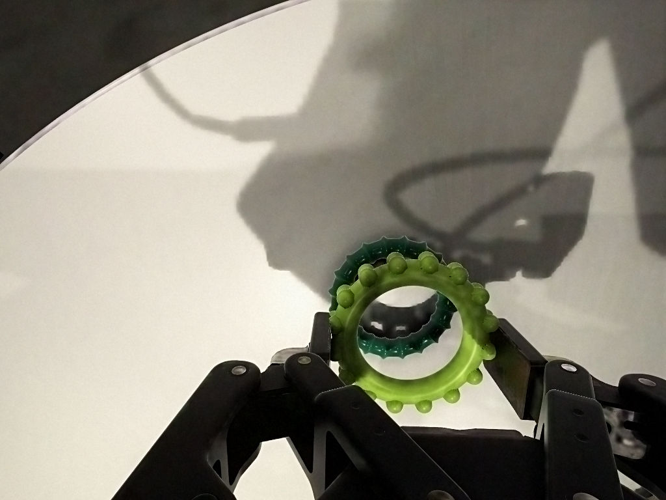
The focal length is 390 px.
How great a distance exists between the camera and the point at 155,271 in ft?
0.644

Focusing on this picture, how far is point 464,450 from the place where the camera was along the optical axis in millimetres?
86

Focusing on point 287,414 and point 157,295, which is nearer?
point 287,414

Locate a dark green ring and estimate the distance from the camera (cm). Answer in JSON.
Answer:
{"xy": [441, 322], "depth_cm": 18.8}

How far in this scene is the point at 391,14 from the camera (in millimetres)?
165

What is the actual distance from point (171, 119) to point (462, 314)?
0.152 metres

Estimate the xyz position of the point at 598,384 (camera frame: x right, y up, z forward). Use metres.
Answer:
(0.080, -0.041, 0.117)

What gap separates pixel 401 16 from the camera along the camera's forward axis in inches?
6.50

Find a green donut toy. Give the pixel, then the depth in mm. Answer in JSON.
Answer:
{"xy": [430, 269], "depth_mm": 142}

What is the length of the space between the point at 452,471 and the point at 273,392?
0.051 meters

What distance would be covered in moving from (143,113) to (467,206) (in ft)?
0.512

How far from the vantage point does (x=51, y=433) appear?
0.730 feet

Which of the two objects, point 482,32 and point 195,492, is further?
point 482,32

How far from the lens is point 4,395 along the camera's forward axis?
0.217 metres

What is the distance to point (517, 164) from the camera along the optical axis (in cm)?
18.0

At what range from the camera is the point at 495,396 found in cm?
21.0

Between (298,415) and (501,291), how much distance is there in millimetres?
128

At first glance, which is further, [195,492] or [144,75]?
[144,75]

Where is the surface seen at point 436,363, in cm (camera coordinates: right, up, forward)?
(5.5, -6.0, 20.6)
